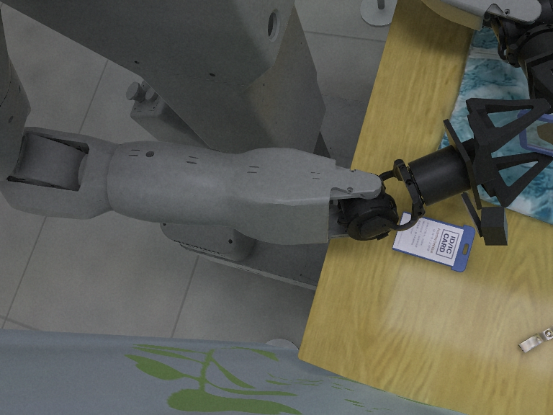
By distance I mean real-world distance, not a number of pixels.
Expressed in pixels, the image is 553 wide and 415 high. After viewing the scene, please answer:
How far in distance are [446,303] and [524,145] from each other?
23.5 centimetres

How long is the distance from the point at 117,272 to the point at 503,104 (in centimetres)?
139.3

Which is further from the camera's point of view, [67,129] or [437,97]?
[67,129]

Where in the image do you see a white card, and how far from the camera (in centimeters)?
(418, 237), 73.4 centimeters

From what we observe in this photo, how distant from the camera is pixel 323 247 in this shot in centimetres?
127.5

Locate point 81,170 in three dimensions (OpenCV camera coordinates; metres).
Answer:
(-0.249, -0.047, 0.655)

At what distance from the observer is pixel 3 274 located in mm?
1776

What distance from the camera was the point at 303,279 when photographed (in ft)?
4.153

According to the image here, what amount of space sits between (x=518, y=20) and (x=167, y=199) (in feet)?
1.617

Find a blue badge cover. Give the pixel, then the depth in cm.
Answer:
[459,259], 71.4 cm

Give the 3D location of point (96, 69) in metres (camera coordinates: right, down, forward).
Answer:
(-0.673, -0.514, 1.914)

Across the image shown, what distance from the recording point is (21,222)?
1815 millimetres

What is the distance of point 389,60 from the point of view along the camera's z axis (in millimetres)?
823

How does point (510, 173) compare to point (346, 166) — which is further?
point (346, 166)

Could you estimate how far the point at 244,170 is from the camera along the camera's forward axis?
24.31 inches

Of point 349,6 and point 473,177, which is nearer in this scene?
point 473,177

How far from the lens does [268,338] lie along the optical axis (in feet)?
4.906

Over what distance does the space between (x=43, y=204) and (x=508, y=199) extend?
0.575 metres

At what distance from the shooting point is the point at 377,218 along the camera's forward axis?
59.4 centimetres
